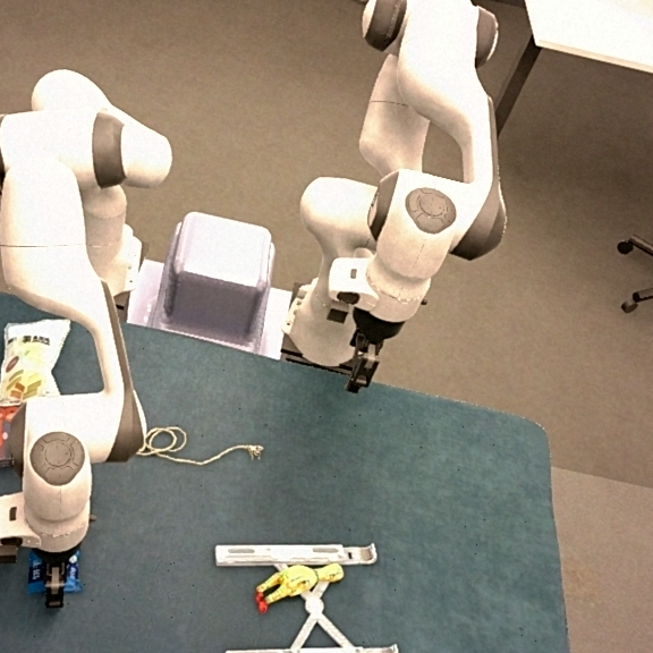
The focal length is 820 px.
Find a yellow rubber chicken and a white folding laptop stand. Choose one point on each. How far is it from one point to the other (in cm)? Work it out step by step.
Yellow rubber chicken: at (288, 582), depth ≈ 130.2 cm
White folding laptop stand: at (276, 553), depth ≈ 135.5 cm
Difference across the image ≈ 3.5 cm
Depth difference = 135.5 - 130.2 = 5.3 cm
Straight-line distance = √(difference across the image² + depth difference²) = √(3.5² + 5.3²) = 6.4 cm
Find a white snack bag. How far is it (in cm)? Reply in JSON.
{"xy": [18, 386], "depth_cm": 147.5}
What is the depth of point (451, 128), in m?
1.21
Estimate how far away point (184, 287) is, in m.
1.79
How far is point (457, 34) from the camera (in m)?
1.19
